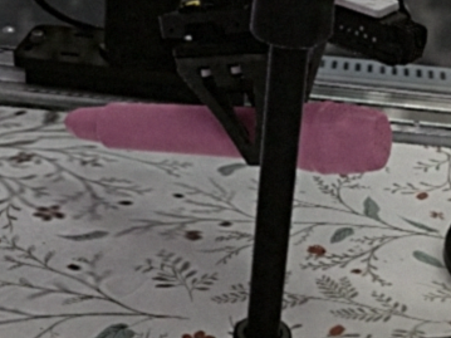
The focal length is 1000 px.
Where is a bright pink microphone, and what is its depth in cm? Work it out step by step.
Position in the image: (168, 122)
Edges: (152, 151), (156, 104)
Size in the image = sqrt((156 - 152)^2 + (151 - 104)^2) = 47 px
True size ≈ 3.2 cm
Distance = focal length * true size / size in the image = 1000 * 3.2 / 47 = 68.1 cm
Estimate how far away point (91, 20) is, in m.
0.950
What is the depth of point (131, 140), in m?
0.664
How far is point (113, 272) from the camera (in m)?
0.617
